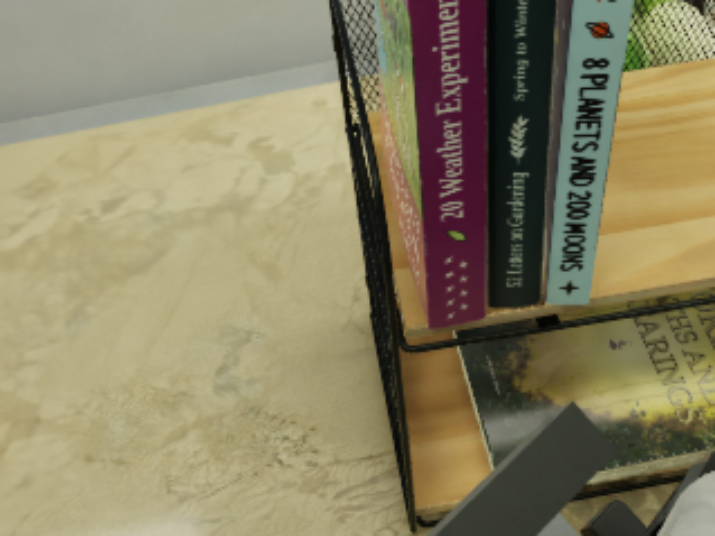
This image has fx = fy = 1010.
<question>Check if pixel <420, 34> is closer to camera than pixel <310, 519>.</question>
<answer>Yes.</answer>
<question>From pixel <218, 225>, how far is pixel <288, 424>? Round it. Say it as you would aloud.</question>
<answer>Eighteen centimetres.</answer>
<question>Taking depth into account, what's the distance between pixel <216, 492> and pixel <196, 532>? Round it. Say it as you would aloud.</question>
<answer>Three centimetres.</answer>
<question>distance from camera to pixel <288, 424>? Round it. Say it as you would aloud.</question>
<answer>Sixty-one centimetres.</answer>
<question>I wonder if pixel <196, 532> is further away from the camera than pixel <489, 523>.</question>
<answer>Yes.</answer>
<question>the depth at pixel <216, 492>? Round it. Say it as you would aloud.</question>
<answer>Fifty-eight centimetres.</answer>
